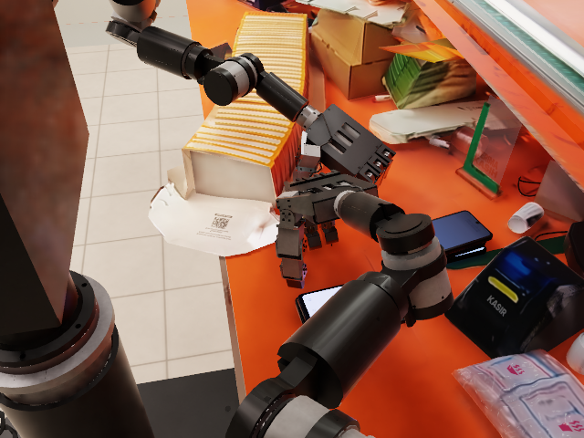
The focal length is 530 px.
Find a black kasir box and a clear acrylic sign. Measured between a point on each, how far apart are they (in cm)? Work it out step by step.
Black kasir box: at (505, 301), depth ≈ 78.8 cm
Clear acrylic sign: at (490, 126), depth ≈ 105.2 cm
Gap across the image ≈ 31.3 cm
Depth gap = 105.2 - 78.8 = 26.4 cm
Straight-line distance = sqrt(gap across the image^2 + depth gap^2) = sqrt(31.3^2 + 26.4^2) = 40.9 cm
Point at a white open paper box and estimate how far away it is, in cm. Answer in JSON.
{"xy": [220, 231], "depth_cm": 100.3}
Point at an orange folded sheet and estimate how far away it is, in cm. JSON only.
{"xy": [438, 51], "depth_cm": 116.4}
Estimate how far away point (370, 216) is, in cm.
63.0
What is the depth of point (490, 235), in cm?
94.4
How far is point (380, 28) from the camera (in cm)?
129.3
